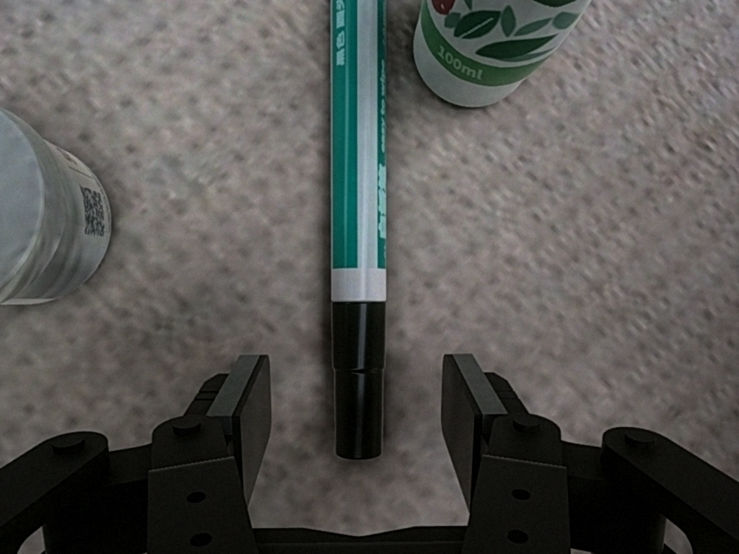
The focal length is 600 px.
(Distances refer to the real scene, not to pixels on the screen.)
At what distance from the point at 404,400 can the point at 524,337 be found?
0.041 meters

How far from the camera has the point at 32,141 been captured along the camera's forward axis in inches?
5.36

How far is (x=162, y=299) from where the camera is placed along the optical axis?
0.179m

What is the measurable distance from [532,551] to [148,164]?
0.155 meters

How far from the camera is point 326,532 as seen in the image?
0.083 meters

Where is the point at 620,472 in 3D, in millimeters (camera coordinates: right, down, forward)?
(42, 32, 100)

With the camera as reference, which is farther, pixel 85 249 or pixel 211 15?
pixel 211 15

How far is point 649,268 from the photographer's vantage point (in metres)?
0.185

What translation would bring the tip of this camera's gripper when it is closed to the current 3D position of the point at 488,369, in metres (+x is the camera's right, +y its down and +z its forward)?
(0.039, -0.002, 0.033)

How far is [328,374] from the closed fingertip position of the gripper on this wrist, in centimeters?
3.2

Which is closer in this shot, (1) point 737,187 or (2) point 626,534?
(2) point 626,534

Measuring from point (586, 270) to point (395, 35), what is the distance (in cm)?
9.3

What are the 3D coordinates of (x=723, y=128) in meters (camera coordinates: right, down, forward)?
(0.110, -0.047, 0.188)

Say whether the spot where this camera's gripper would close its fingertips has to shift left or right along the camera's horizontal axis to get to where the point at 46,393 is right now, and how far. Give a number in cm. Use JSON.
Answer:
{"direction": "left", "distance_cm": 9.2}

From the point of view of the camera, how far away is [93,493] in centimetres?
9.9

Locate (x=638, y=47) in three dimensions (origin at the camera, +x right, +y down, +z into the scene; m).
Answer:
(0.084, -0.072, 0.188)

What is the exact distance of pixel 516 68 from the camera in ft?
0.488

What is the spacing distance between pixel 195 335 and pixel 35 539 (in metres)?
0.075

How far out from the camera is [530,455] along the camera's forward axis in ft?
0.326

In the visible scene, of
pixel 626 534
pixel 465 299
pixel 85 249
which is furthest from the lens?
pixel 465 299

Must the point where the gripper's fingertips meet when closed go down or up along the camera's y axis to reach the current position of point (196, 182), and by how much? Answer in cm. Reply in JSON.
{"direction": "up", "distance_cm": 5.8}

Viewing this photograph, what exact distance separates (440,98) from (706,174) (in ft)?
0.283

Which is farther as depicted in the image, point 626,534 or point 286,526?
point 286,526

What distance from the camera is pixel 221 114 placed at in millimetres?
182

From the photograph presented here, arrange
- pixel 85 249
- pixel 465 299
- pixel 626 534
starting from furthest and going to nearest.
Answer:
1. pixel 465 299
2. pixel 85 249
3. pixel 626 534

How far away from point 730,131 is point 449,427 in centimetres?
13.1

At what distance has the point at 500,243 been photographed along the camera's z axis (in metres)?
0.184
